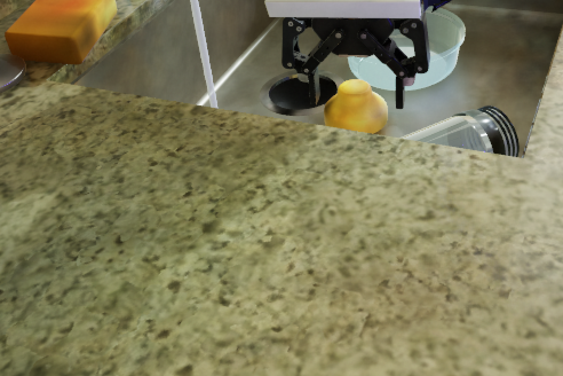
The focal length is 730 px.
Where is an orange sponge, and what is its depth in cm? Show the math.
Location: (32, 37)
Edges: (13, 23), (107, 26)
Apparent size = √((107 - 13)² + (26 - 23)²) = 94 px
True size ≈ 8.2 cm
Distance from the camera = focal length × true size / apparent size = 730 × 8.2 / 94 = 63.7 cm
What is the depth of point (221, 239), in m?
0.437
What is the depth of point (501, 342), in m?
0.357
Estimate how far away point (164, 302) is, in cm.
40.1
